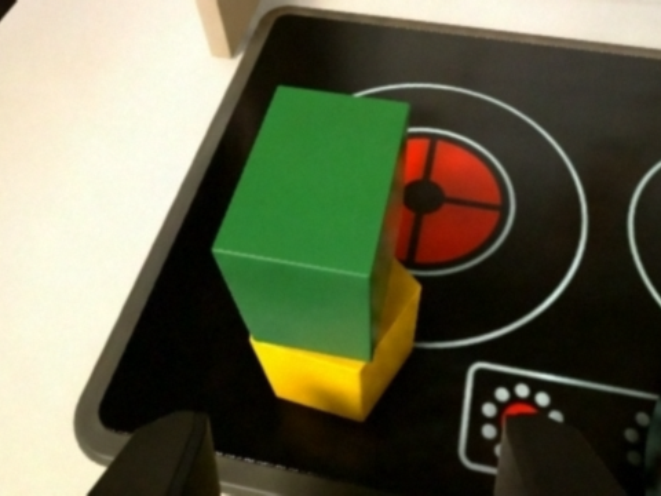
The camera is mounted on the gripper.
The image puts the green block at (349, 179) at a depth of 0.097 metres.
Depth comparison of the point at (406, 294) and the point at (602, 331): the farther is the point at (602, 331).
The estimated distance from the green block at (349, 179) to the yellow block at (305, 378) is 0.056 metres.
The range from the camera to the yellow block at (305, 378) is 0.133 metres.
